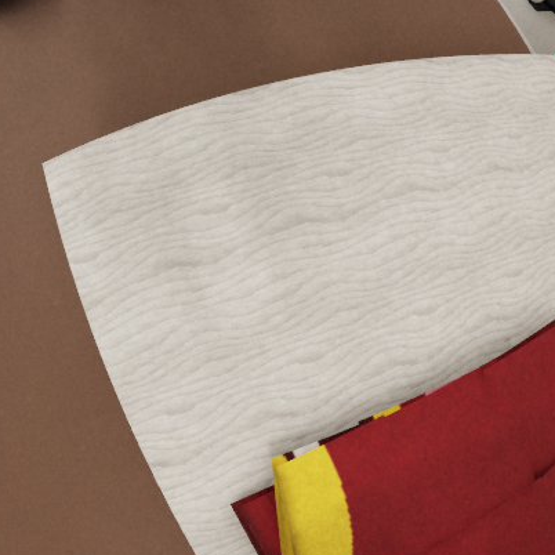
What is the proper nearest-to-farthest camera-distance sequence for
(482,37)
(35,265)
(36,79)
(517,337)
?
(517,337) → (35,265) → (36,79) → (482,37)

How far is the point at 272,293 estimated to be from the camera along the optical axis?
0.624 feet

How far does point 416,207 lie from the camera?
20.9cm

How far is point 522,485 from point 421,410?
0.076 meters

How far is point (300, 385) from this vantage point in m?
0.186

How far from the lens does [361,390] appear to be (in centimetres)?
18.9

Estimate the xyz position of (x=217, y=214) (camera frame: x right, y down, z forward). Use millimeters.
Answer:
(-28, -29, 192)

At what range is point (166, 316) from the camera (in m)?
0.182

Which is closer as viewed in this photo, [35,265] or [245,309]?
[245,309]

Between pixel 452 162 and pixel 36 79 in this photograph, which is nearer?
pixel 452 162

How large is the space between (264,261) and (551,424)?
0.582ft

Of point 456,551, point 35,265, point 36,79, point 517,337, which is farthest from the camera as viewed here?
point 36,79

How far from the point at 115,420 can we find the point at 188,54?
11.70 inches

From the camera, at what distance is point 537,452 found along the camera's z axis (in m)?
0.179

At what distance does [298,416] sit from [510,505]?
0.122 meters

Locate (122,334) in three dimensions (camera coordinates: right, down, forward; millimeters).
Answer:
(-70, 24, 177)

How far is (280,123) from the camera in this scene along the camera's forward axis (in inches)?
8.05

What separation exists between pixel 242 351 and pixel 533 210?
19.3 cm

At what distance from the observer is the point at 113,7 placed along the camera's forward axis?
0.318m

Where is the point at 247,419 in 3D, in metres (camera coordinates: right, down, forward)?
(-0.014, 0.063, 0.180)

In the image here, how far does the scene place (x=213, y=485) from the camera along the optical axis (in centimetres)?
17.2

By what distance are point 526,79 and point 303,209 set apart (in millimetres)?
204

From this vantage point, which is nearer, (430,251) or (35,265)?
(430,251)
